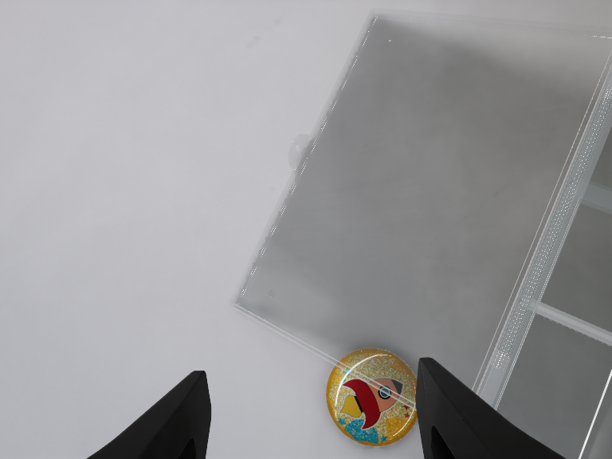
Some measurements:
To point right at the surface at 72,72, the image-frame shift for the gripper is up.
The remaining forward travel before the fingers are even with the surface at 237,366 is 3.8 inches.
Taken left-right from the claw, the surface at 72,72 is located 5.9 inches to the left.
The surface at 26,376 is positioned to the gripper's left.
Along the gripper's pointing direction, the surface at 26,376 lies ahead of the fingertips by 4.1 inches.
